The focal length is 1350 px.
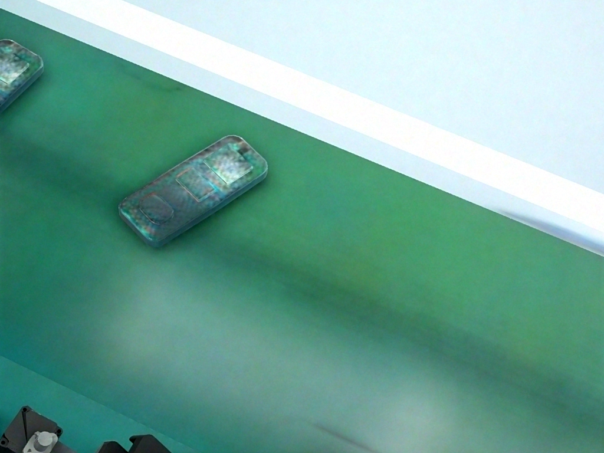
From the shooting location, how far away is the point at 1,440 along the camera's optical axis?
687 millimetres

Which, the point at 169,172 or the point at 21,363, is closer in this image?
the point at 21,363

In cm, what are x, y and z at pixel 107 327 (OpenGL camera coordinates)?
(-13.6, -7.1, -94.2)

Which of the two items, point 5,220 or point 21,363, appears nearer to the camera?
point 21,363

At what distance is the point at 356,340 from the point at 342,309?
0.088ft

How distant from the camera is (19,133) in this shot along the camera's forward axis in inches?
40.81

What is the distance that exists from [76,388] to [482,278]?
12.01 inches

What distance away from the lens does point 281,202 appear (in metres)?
1.02

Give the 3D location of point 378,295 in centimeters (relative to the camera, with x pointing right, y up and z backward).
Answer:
(5.6, -5.0, -97.5)

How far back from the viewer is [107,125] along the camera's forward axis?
1048mm

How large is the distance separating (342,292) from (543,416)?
0.547 feet

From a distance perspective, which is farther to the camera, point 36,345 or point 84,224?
point 84,224

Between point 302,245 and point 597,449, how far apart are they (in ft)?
0.84

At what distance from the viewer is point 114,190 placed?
1.01 m

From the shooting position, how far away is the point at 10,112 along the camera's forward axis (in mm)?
1048

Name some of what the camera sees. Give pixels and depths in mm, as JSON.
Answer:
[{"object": "dark phone", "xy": [156, 212], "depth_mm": 986}]

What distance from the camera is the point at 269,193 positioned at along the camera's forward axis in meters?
1.02

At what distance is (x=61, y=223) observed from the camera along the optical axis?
99.0 centimetres
